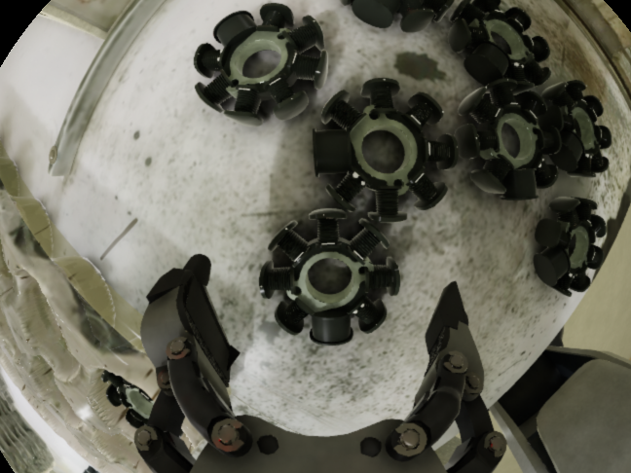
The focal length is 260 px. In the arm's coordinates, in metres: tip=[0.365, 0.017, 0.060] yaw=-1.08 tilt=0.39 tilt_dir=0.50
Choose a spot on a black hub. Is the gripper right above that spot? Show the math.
Black hub: at (331, 309)
Spot straight below the gripper: (329, 257)
Gap right in the image ≈ 0.002 m
Gap up in the image ≈ -0.028 m
Image right, in the arm's axes = (cos(yaw), sin(yaw)) = (cos(-1.08), sin(-1.08)) = (0.471, -0.882)
Image up, in the arm's axes = (-sin(yaw), cos(yaw)) = (0.882, 0.471)
Move = gap right × image right + gap up × image up = 0.002 × (0.471, -0.882) + (-0.028) × (0.882, 0.471) = (-0.024, -0.015) m
New position = tip + move = (0.365, 0.017) + (-0.024, -0.015) = (0.341, 0.002) m
Distance to move = √((-0.024)² + (-0.015)²) = 0.028 m
Lined up (within 0.02 m)? 0.028 ≥ 0.02, so no
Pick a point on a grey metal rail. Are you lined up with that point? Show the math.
Grey metal rail: at (68, 150)
Spot straight below the gripper: (329, 257)
Gap right in the image ≈ -0.237 m
Gap up in the image ≈ 0.105 m
Image right, in the arm's axes = (cos(yaw), sin(yaw)) = (cos(-1.08), sin(-1.08)) = (0.471, -0.882)
Image up, in the arm's axes = (-sin(yaw), cos(yaw)) = (0.882, 0.471)
Move = gap right × image right + gap up × image up = -0.237 × (0.471, -0.882) + 0.105 × (0.882, 0.471) = (-0.019, 0.258) m
New position = tip + move = (0.365, 0.017) + (-0.019, 0.258) = (0.346, 0.275) m
Distance to move = √((-0.019)² + 0.258²) = 0.259 m
Lined up (within 0.02 m)? 0.259 ≥ 0.02, so no
